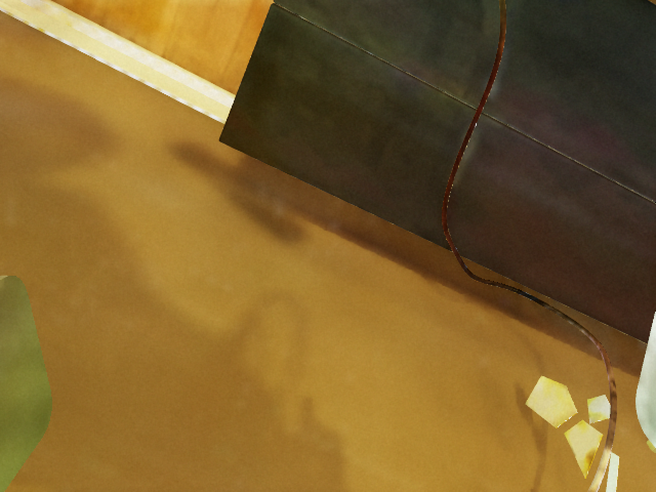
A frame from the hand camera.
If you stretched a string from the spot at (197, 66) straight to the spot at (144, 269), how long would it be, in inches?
24.9 in.
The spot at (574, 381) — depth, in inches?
32.2 in.
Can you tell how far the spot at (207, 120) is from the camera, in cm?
97.7 cm.
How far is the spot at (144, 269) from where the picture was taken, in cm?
55.2 cm.
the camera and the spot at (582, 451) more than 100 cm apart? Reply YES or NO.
NO.
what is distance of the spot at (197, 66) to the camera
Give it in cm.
104.9 cm.
